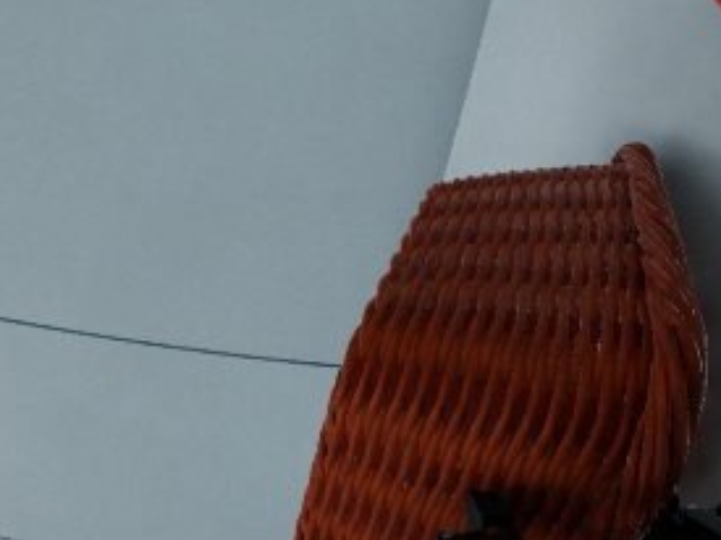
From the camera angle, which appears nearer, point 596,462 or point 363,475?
point 596,462

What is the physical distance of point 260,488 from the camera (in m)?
0.83

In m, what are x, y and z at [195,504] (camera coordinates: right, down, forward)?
(-0.202, 0.296, 0.844)

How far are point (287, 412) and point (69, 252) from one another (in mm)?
289

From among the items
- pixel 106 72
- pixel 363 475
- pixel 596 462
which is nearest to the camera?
pixel 596 462

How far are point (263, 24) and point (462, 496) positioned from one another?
0.45 metres

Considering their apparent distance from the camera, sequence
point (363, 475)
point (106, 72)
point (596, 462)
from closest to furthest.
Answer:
1. point (596, 462)
2. point (363, 475)
3. point (106, 72)

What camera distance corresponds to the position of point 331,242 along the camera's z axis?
0.65 metres

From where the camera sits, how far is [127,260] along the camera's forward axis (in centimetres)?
64.4

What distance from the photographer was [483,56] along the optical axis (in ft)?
1.79

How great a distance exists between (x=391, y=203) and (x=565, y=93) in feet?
0.86

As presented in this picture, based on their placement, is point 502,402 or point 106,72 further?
point 106,72

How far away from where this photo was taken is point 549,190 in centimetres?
26.8

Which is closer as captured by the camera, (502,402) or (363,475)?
(502,402)

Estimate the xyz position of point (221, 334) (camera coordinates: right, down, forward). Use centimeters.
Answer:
(-13.7, 6.5, 70.0)

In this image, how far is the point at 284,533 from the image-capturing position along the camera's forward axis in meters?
0.89

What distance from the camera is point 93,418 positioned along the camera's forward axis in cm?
75.1

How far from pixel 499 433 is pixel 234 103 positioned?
45.7 cm

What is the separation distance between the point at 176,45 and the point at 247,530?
2.041 feet

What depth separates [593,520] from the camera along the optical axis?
163mm

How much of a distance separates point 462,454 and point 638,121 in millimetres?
207

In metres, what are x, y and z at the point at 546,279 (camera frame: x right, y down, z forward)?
(0.056, 0.003, 0.209)

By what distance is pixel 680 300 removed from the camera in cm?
17.2
